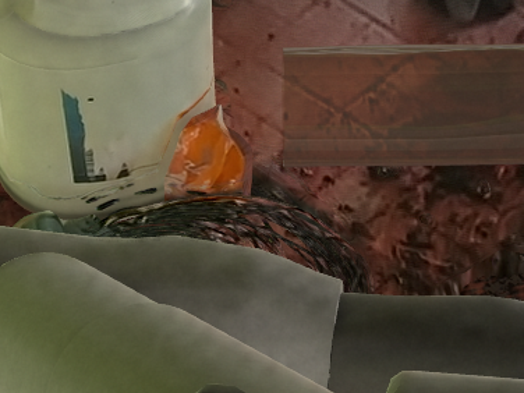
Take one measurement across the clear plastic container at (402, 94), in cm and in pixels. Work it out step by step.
Real span ≈ 8.6 cm
Edge pixels: (402, 44), (403, 165)
Span in pixels = √((403 − 402)² + (165 − 44)²) = 121 px
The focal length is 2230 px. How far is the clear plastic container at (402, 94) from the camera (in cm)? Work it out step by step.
Depth = focal length × real span ÷ span in pixels = 2230 × 8.6 ÷ 121 = 158.5 cm
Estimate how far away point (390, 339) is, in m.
1.063
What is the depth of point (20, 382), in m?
0.996
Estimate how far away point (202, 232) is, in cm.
148.9
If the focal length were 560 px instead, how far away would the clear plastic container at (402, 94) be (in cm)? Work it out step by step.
Depth = focal length × real span ÷ span in pixels = 560 × 8.6 ÷ 121 = 39.8 cm
